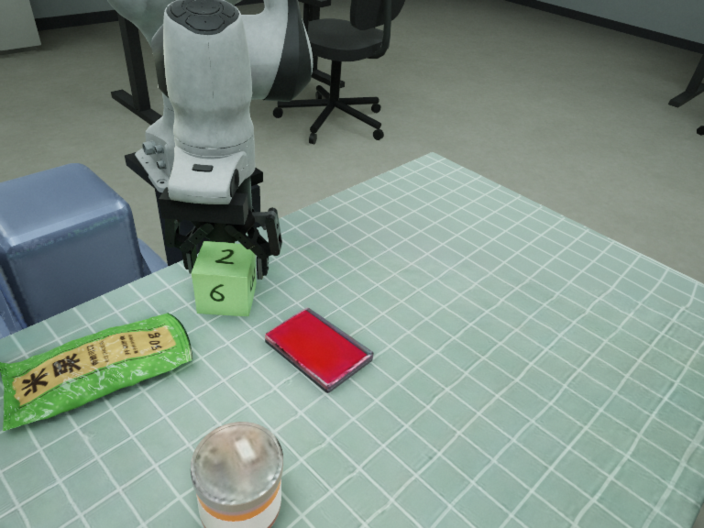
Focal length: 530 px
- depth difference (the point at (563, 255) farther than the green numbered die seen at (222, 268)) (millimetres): 211
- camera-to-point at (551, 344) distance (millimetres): 727
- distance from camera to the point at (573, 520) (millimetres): 534
